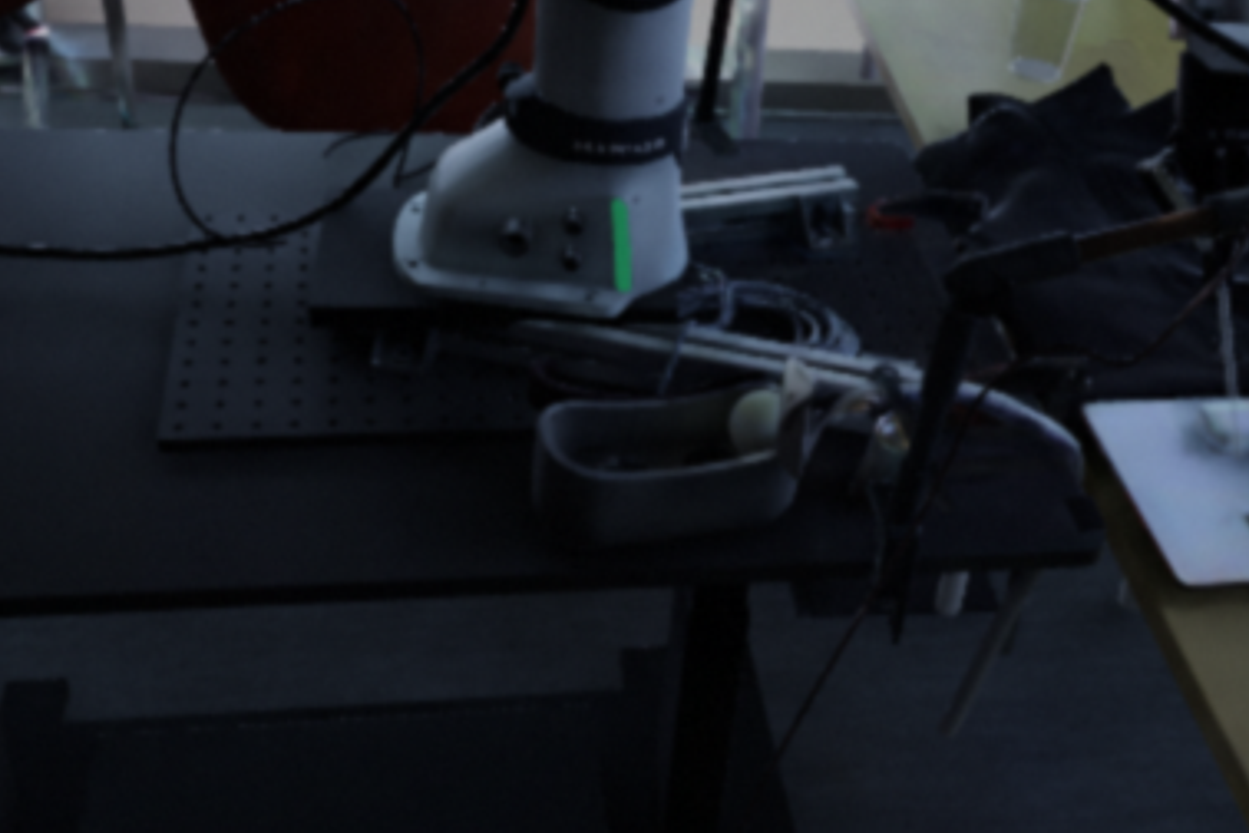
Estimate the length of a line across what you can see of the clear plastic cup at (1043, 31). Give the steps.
Actual size: about 9.8 cm
Endpoints: (1034, 81), (1049, 0)
Apparent size = sqrt((1049 - 1034)^2 + (81 - 0)^2) = 82 px
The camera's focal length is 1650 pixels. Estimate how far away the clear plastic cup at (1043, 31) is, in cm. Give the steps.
Distance from the camera = focal length * actual size / apparent size = 1650 * 9.8 / 82 = 197.2 cm
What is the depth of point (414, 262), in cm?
122.3
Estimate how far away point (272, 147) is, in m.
1.483
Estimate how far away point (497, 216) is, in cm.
118.9
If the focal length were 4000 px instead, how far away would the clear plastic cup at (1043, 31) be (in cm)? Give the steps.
Distance from the camera = focal length * actual size / apparent size = 4000 * 9.8 / 82 = 478.0 cm
